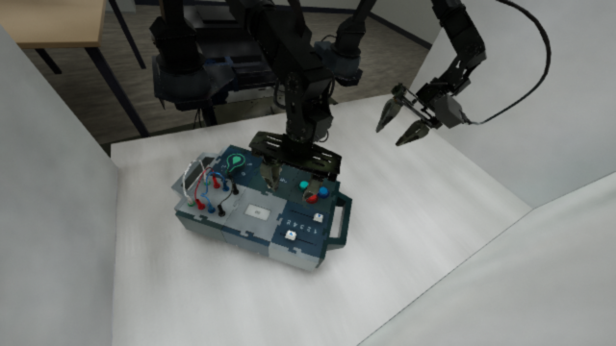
I need to know which is nearer the camera, the point at column 218, row 148 or the point at column 312, row 89. -> Looks like the point at column 312, row 89.
The point at column 74, row 16 and the point at column 229, row 333: which of them is farther from the lens? -> The farther one is the point at column 74, row 16.
Work out how far the point at column 144, row 342 is from the point at column 218, row 148. Measure in m. -> About 0.475 m apart.
distance camera the point at column 160, row 66
Measure in m. -> Its depth is about 0.547 m.
